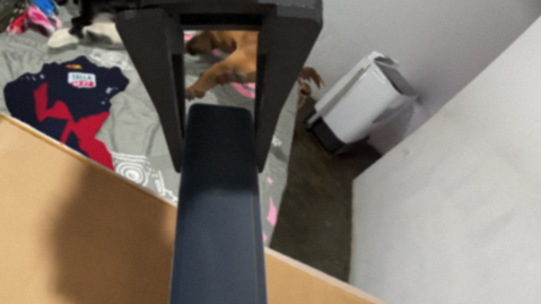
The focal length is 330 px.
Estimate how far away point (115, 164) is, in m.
0.732
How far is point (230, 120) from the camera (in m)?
0.168
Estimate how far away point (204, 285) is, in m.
0.116
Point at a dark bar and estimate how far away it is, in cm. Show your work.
Position in the image: (214, 276)
Endpoints: (170, 278), (266, 278)
Apparent size = 266 - 170 = 96 px
True size: about 3.5 cm
Distance = focal length * true size / apparent size = 330 * 3.5 / 96 = 12.0 cm
